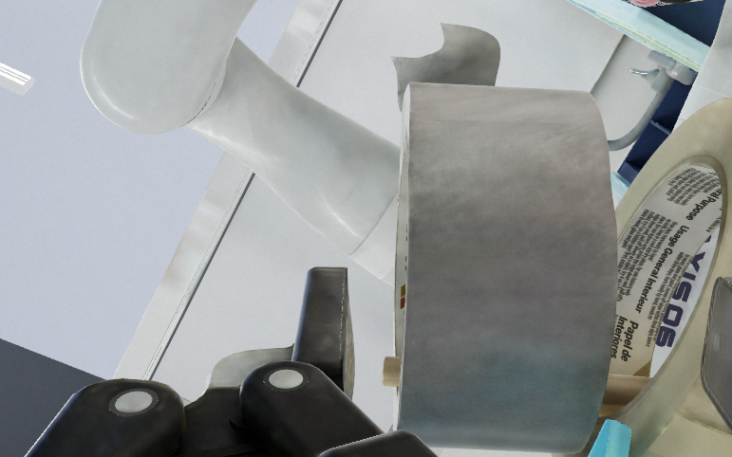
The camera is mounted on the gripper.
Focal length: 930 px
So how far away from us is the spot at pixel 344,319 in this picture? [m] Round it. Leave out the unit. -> 0.14
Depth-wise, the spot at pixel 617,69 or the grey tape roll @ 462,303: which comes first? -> grey tape roll @ 462,303
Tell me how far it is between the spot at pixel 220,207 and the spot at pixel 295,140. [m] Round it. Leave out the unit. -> 0.87
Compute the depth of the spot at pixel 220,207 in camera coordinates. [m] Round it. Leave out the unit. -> 1.54
